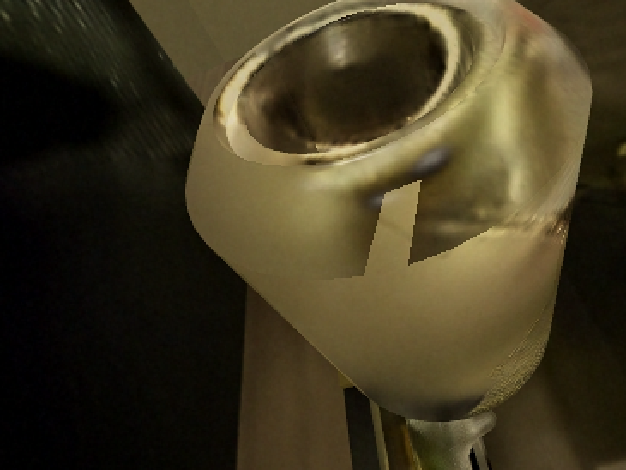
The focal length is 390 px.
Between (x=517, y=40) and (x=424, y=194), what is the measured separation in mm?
57

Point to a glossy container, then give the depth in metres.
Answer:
(383, 196), 0.100 metres

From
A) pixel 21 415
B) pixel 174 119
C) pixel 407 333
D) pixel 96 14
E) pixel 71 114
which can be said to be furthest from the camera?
pixel 174 119

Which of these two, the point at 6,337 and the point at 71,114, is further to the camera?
the point at 71,114

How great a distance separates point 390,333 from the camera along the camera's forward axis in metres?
0.132

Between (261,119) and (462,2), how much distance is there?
0.090 m

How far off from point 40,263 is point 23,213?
0.022 metres

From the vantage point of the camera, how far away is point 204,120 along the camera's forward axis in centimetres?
15.0

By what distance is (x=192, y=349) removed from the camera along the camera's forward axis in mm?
258

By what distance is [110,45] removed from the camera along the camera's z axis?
28.1 centimetres

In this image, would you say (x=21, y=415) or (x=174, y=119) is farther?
(x=174, y=119)

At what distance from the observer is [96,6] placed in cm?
28.1

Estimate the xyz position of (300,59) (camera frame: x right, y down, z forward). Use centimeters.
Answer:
(-0.3, -7.8, 17.6)

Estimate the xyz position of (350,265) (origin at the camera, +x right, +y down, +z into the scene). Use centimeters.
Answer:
(1.1, 0.8, 10.5)

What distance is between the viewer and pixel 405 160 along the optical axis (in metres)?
0.099

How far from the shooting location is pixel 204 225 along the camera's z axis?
0.457ft

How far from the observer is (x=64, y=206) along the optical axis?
205 mm

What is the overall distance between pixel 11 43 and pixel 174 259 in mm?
134
